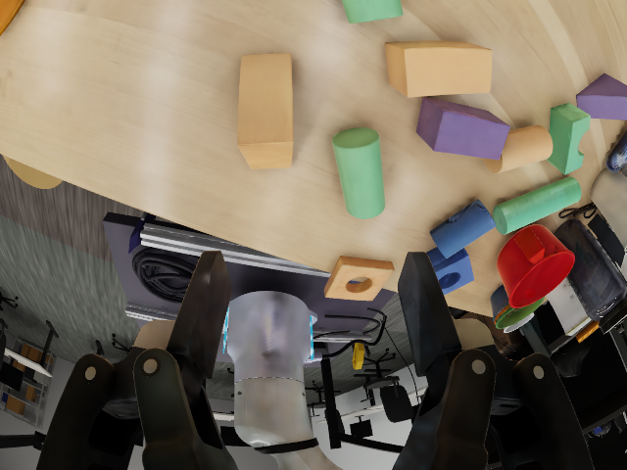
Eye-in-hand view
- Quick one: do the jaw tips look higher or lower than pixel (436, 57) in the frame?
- Lower
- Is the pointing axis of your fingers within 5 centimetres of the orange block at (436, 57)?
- Nope
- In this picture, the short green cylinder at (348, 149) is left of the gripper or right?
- Right
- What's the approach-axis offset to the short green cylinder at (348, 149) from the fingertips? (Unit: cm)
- 12.3 centimetres
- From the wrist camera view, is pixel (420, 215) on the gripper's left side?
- Nope
